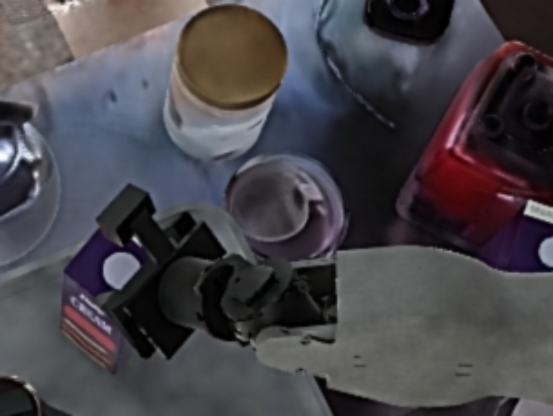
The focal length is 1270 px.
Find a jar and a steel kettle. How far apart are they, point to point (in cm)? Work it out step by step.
Jar: at (202, 124), depth ≈ 146.9 cm
Steel kettle: at (26, 211), depth ≈ 144.0 cm
Offset across the image ≈ 22.5 cm
Depth offset = 146.9 − 144.0 = 2.9 cm
Straight-line distance = √(offset across the image² + depth offset²) = √(22.5² + 2.9²) = 22.7 cm
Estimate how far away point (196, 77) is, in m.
1.41
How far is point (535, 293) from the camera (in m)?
0.93
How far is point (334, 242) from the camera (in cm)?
147.1
